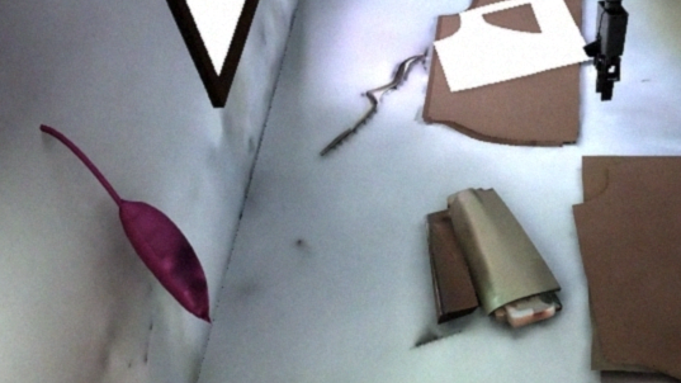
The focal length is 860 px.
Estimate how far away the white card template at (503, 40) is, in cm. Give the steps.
True size ≈ 37.2 cm
Endpoints: (438, 56), (575, 23)
Size in the image = √((575 - 438)² + (56 - 23)²) = 141 px
Depth = focal length × true size / size in the image = 860 × 37.2 / 141 = 226.9 cm
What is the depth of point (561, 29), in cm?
227.8
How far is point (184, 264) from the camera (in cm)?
146.5
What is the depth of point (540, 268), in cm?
178.1
